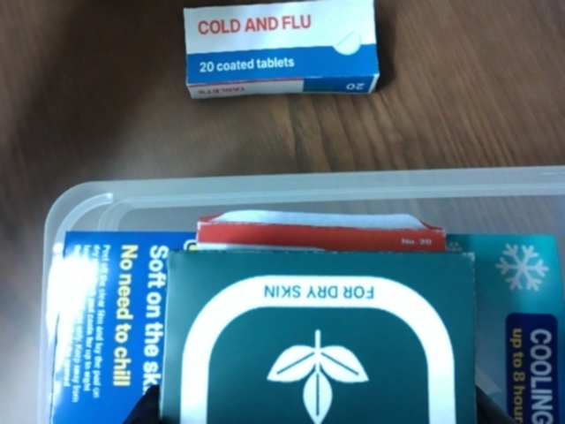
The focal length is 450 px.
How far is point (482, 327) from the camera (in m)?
0.153
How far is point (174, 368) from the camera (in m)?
0.086
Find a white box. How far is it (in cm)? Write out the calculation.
Pixel: (329, 48)
Endpoints: (186, 51), (375, 45)
Span in the image = √((375 − 186)² + (51 − 45)²) = 189 px
Physical span ≈ 11.5 cm
Distance = focal length × physical span / span in the image = 450 × 11.5 / 189 = 27.4 cm
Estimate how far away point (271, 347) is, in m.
0.086
